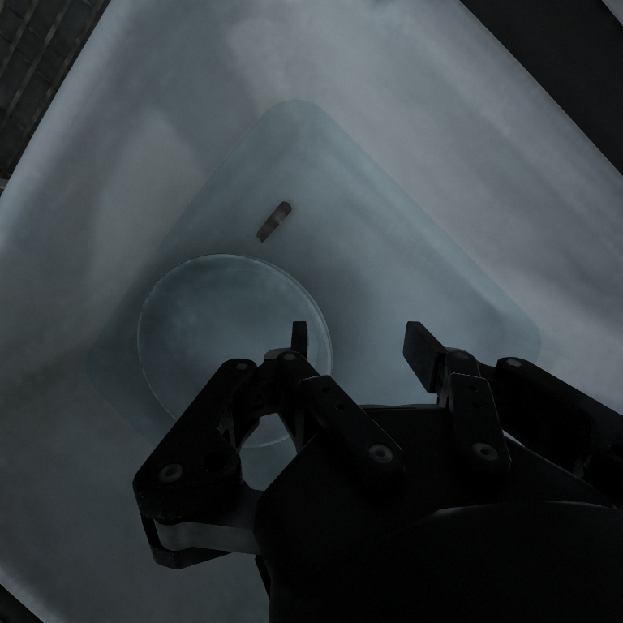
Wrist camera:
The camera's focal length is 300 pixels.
(1) The metal sink grid at (80, 36) — depth? Use a full sentence.
Solution: As far as I can tell, the metal sink grid at (80, 36) is 29.8cm from the camera.
(2) What's the camera depth reading for the surface at (589, 208)? Use a full sentence.
Solution: Relative to the camera, the surface at (589, 208) sits at a depth of 9.6cm.
(3) From the surface at (589, 208), how far is the surface at (72, 148)? Use a full sentence.
Solution: The surface at (589, 208) and the surface at (72, 148) are 20.4cm apart.
(4) What is the distance between the camera and the surface at (397, 418)? Use a full sentence.
Solution: The camera's distance to the surface at (397, 418) comes out to 9.2cm.
(5) Check which of the surface at (263, 388) and the surface at (72, 148) is farther from the camera. Use a full sentence.
Solution: Between the surface at (72, 148) and the surface at (263, 388), the one that lies farther from the camera is the surface at (72, 148).
(6) From where this photo was taken, how far away is the surface at (573, 24)? Use a full sentence.
Solution: The distance between the lens and the surface at (573, 24) is 8.9cm.
(7) If I'm looking through this camera, how far away is the surface at (225, 594)? Use a full sentence.
Solution: From the lens, the surface at (225, 594) is about 25.2cm away.
(8) Please report the distance between the lens and the surface at (413, 451). Use a full sentence.
Solution: From the lens, the surface at (413, 451) is about 8.0cm away.
